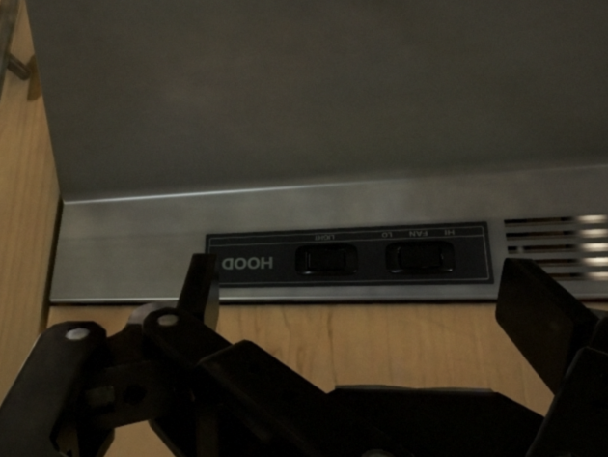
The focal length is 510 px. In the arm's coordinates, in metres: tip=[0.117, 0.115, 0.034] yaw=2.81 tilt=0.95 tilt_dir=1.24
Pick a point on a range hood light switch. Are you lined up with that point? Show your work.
Range hood light switch: pixel (323, 262)
Where the gripper would land if it went straight down: (341, 8)
Offset right in the picture ≈ 0.001 m
Offset up in the picture ≈ -0.087 m
Picture right, in the arm's axes = (cos(yaw), sin(yaw)) = (cos(2.81), sin(2.81)) = (-0.946, 0.326)
Picture up, in the arm's axes = (-sin(yaw), cos(yaw)) = (-0.326, -0.946)
Move = offset right × picture right + offset up × picture up = 0.001 × (-0.946, 0.326) + (-0.087) × (-0.326, -0.946) = (0.027, 0.083) m
Target = tip + move = (0.117, 0.115) + (0.027, 0.083) = (0.144, 0.198) m
Length of the move = √(0.027² + 0.083²) = 0.087 m
Lined up (within 0.02 m)? 0.087 ≥ 0.02, so no
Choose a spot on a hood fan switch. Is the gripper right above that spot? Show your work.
Hood fan switch: pixel (429, 259)
Where the gripper would land if it went straight down: (341, 8)
Offset right in the picture ≈ 0.051 m
Offset up in the picture ≈ -0.074 m
Picture right, in the arm's axes = (cos(yaw), sin(yaw)) = (cos(2.81), sin(2.81)) = (-0.946, 0.326)
Picture up, in the arm's axes = (-sin(yaw), cos(yaw)) = (-0.326, -0.946)
Move = offset right × picture right + offset up × picture up = 0.051 × (-0.946, 0.326) + (-0.074) × (-0.326, -0.946) = (-0.024, 0.087) m
Target = tip + move = (0.117, 0.115) + (-0.024, 0.087) = (0.093, 0.202) m
Length of the move = √((-0.024)² + 0.087²) = 0.090 m
Lined up (within 0.02 m)? 0.090 ≥ 0.02, so no
